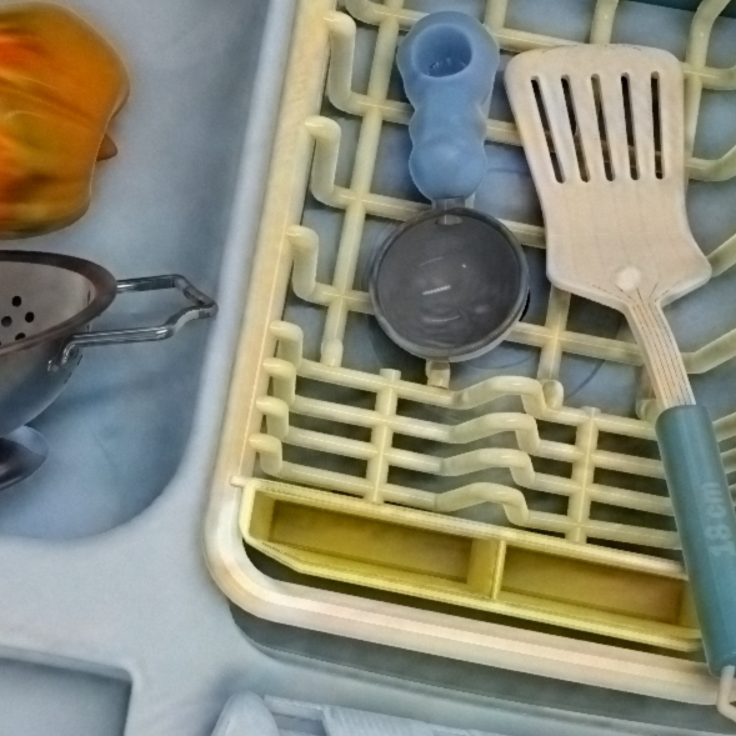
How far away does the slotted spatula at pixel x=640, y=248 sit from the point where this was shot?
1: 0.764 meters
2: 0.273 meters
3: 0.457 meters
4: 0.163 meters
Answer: 3
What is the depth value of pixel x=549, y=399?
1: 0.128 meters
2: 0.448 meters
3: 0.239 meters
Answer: 2
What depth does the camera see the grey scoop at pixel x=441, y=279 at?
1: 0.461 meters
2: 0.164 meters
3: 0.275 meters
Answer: 1
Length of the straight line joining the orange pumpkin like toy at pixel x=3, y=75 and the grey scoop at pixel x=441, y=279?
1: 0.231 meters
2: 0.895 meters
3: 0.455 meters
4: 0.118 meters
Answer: 4
